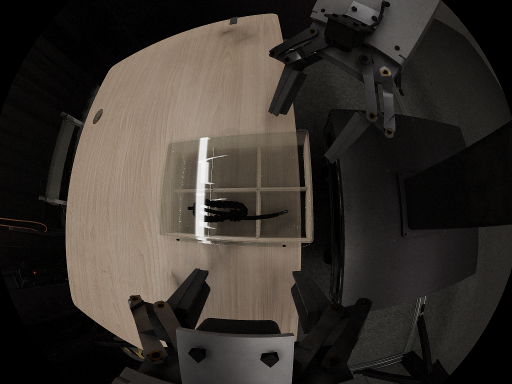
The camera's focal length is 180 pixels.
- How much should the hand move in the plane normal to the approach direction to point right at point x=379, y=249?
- right 315mm, down 79mm
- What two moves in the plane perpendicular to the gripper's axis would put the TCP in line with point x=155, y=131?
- left 181mm, up 182mm
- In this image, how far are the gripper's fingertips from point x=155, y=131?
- roughly 296mm
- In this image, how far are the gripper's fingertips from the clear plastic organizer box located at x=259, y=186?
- roughly 90mm
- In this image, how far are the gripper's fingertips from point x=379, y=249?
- roughly 389mm
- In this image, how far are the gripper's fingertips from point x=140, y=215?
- roughly 221mm
